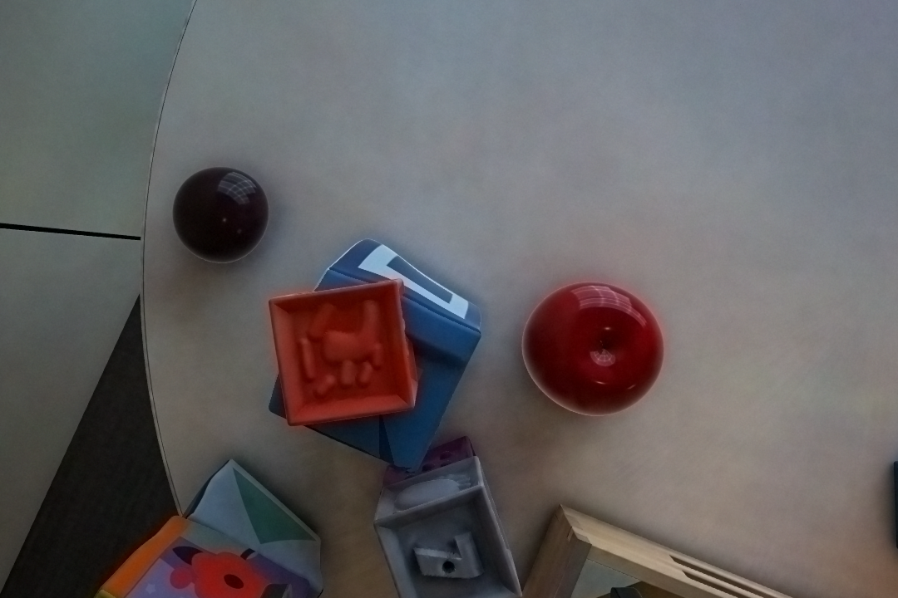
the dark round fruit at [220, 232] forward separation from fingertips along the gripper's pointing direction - 17.9 centimetres.
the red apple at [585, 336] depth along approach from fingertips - 15.3 centimetres.
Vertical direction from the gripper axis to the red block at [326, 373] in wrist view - Up.
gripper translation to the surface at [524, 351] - Right 4.6 centimetres, then up 4.0 centimetres, then forward 17.9 centimetres.
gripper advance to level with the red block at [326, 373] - 9.2 centimetres.
